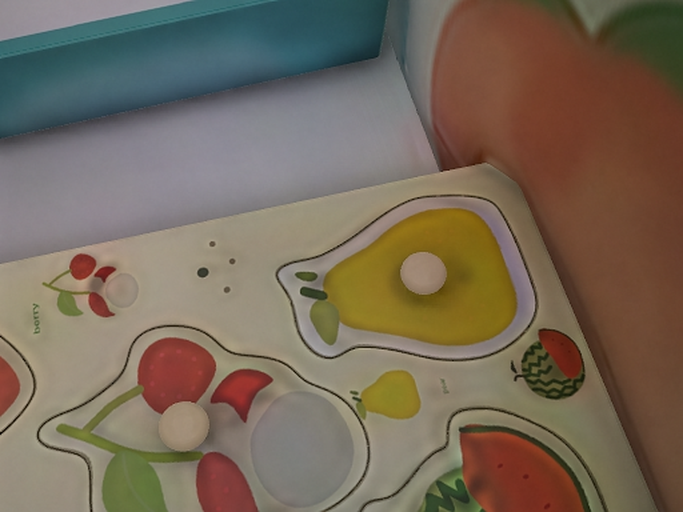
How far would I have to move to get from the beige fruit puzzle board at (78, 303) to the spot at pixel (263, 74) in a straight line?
91 mm
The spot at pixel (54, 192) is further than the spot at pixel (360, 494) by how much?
48 mm
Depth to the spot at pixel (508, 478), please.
199 mm
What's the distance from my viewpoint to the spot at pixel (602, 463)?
200 mm
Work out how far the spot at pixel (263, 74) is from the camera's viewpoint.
259 mm
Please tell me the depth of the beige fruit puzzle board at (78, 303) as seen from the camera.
221 mm
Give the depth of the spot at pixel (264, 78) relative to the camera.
261 mm
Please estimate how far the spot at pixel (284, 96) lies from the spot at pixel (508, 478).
134 mm
